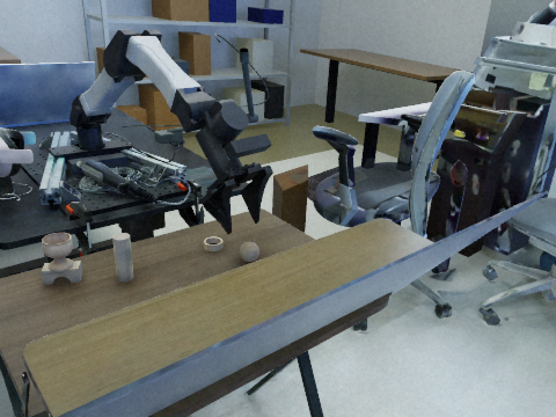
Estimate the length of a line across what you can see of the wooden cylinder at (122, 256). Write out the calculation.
True size ~ 9.4 cm
Edge pixels: (120, 232), (125, 281)
Size in pixels = sqrt((125 - 120)**2 + (281 - 232)**2) = 49 px
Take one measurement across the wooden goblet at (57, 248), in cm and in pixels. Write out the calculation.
True size ~ 7.1 cm
Edge pixels: (55, 232), (62, 270)
Size in pixels = sqrt((62 - 55)**2 + (270 - 232)**2) = 39 px
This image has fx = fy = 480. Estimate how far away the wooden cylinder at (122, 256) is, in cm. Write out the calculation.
Distance = focal length * true size / size in pixels = 480 * 9.4 / 49 = 92.1 cm
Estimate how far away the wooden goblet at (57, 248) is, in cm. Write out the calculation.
Distance = focal length * true size / size in pixels = 480 * 7.1 / 39 = 87.4 cm
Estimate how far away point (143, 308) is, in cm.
62.9
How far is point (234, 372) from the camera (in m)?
0.718
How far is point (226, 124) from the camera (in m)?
0.896
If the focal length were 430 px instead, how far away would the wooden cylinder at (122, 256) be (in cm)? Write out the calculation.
Distance = focal length * true size / size in pixels = 430 * 9.4 / 49 = 82.5 cm
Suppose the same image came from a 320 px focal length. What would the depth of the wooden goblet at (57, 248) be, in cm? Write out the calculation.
Distance = focal length * true size / size in pixels = 320 * 7.1 / 39 = 58.3 cm
